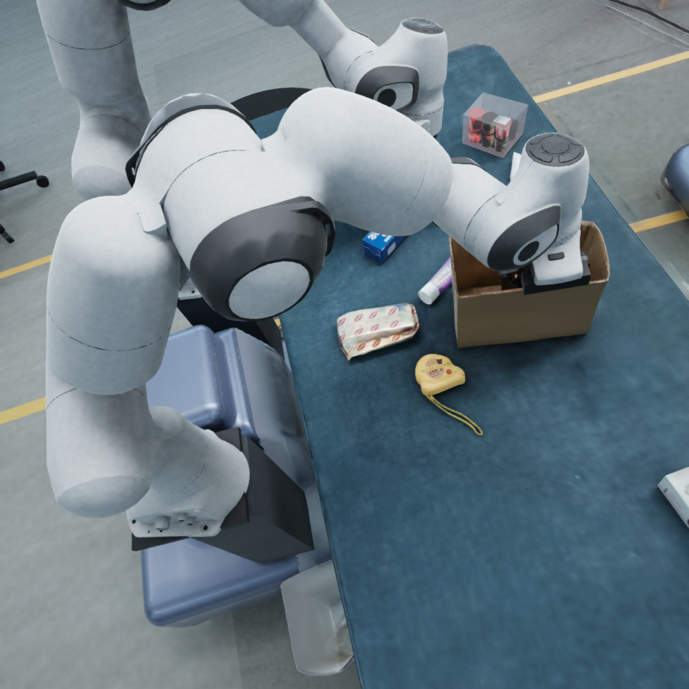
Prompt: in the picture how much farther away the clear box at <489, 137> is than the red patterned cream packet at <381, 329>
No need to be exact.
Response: about 18 cm

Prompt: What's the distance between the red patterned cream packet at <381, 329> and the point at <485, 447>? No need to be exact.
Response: about 28 cm

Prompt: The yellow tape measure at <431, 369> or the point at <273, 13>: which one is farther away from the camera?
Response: the yellow tape measure at <431, 369>

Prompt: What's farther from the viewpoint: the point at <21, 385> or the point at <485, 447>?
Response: the point at <21, 385>

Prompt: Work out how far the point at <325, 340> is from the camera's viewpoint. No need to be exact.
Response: about 101 cm

